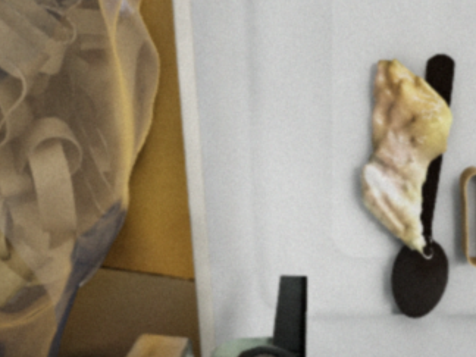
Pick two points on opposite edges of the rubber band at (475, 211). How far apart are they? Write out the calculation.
True size ≈ 5.9 cm
Edges: (475, 167), (475, 267)
Size in pixels = 267 - 167 = 100 px
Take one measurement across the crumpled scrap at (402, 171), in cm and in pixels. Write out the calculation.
True size ≈ 8.7 cm
Edges: (394, 234), (416, 76)
Size in pixels = √((416 - 394)² + (234 - 76)²) = 160 px
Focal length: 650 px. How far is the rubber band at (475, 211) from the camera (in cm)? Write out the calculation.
Depth = focal length × true size / size in pixels = 650 × 5.9 / 100 = 38.4 cm
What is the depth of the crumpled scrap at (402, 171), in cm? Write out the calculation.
Depth = focal length × true size / size in pixels = 650 × 8.7 / 160 = 35.3 cm
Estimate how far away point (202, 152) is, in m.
0.21
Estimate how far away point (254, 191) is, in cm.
37.0
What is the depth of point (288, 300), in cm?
14.6
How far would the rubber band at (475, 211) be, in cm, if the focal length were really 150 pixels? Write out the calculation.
Depth = focal length × true size / size in pixels = 150 × 5.9 / 100 = 8.8 cm
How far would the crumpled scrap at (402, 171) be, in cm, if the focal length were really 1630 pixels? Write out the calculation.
Depth = focal length × true size / size in pixels = 1630 × 8.7 / 160 = 88.6 cm
